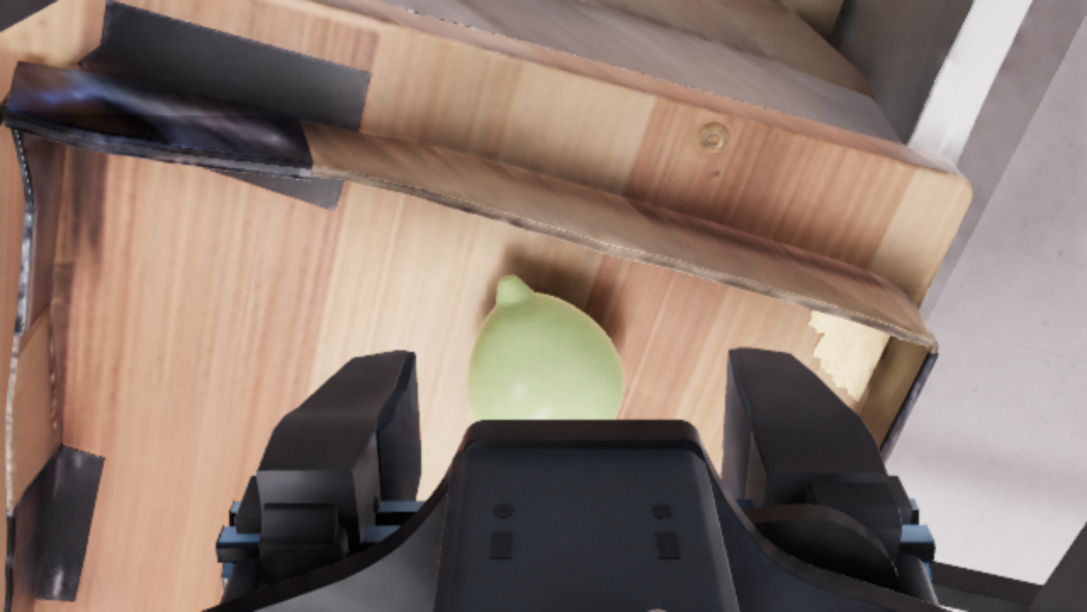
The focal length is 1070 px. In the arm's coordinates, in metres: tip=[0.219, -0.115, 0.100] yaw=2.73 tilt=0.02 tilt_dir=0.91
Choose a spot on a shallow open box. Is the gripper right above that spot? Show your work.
Shallow open box: at (58, 107)
Going straight down, the gripper lands at: (563, 251)
Offset right in the image ~ -0.099 m
Offset up in the image ~ 0.040 m
Image right, in the arm's axes = (cos(yaw), sin(yaw)) = (cos(2.73), sin(2.73)) = (-0.916, 0.400)
Image up, in the arm's axes = (-sin(yaw), cos(yaw)) = (-0.400, -0.916)
Move = offset right * image right + offset up * image up = -0.099 * (-0.916, 0.400) + 0.040 * (-0.400, -0.916) = (0.075, -0.076) m
Goal = tip + move = (0.219, -0.115) + (0.075, -0.076) = (0.294, -0.191) m
Distance to move = sqrt(0.075**2 + (-0.076)**2) = 0.107 m
Lined up (within 0.02 m)? 0.107 >= 0.02, so no
